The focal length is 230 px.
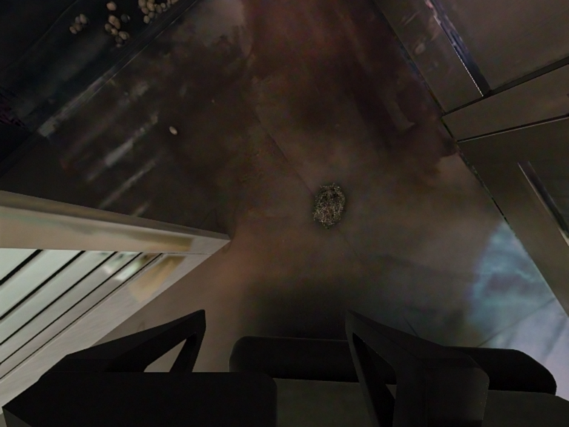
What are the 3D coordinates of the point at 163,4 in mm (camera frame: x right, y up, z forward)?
(-187, 322, 352)

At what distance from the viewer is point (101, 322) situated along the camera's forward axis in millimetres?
381

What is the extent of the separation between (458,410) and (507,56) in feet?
1.20

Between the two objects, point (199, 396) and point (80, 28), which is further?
point (80, 28)

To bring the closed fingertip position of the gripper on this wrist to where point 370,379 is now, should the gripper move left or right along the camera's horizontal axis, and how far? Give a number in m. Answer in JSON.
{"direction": "right", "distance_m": 0.048}

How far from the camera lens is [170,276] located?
1.277 feet

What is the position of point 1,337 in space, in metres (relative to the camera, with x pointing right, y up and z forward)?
(-0.320, -0.140, 0.257)

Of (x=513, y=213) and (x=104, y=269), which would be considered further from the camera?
(x=513, y=213)

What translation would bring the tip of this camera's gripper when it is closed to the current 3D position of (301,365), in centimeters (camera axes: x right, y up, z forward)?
(3.0, -15.4, 18.5)

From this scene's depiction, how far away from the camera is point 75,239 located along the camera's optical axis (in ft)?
0.64

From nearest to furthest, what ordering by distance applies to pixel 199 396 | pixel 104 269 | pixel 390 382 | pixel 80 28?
pixel 199 396 → pixel 104 269 → pixel 390 382 → pixel 80 28

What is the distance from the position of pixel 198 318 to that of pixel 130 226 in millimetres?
142

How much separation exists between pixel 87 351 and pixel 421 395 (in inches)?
4.34

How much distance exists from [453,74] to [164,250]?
46.2 centimetres

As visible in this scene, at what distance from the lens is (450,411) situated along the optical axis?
7.1cm

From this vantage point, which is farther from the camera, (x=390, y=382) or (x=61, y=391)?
(x=390, y=382)

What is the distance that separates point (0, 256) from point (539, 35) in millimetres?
514

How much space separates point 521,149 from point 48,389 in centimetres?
45.3

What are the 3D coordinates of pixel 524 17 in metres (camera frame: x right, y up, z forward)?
(0.239, 0.195, 0.227)

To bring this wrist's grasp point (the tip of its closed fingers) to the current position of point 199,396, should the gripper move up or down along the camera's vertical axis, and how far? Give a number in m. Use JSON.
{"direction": "up", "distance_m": 0.018}

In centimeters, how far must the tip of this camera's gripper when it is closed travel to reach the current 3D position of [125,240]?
18.7

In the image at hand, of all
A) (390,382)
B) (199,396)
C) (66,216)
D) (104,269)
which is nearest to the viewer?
(199,396)

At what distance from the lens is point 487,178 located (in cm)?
37.7

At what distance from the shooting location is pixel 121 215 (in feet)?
0.72

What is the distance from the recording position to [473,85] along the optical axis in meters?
0.30

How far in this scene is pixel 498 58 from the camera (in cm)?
27.0

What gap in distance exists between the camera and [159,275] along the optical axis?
360mm
